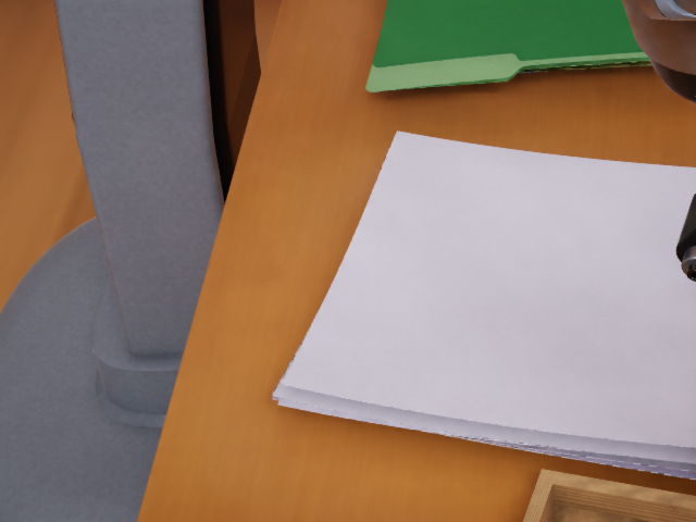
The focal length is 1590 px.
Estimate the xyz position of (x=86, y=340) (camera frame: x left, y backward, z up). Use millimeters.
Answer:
(279, -1699, -85)

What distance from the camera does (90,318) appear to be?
172.4cm

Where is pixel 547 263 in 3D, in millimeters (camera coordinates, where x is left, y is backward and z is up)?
(-117, -930, -2)

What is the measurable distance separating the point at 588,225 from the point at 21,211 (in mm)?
1517

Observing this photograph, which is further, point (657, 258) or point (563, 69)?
point (563, 69)

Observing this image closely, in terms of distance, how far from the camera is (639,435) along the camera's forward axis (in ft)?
2.674

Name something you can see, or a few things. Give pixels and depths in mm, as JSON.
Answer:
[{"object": "wooden tray", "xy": [624, 501], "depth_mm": 793}, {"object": "white paper sheet", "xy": [563, 320], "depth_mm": 898}, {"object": "paper sheets", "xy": [681, 474], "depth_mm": 807}]

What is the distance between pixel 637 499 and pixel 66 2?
685mm

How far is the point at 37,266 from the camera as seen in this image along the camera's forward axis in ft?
5.984

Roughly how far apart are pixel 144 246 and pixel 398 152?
50.5cm

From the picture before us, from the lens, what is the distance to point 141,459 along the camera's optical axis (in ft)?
5.133

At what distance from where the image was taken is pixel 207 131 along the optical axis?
1.348 meters

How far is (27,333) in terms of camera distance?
1.732 meters

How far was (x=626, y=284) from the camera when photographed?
91.0 cm

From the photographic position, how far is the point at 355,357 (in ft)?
2.917

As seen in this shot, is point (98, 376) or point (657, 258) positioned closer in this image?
point (657, 258)

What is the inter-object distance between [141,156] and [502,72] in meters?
0.436

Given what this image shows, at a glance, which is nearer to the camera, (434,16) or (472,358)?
(472,358)
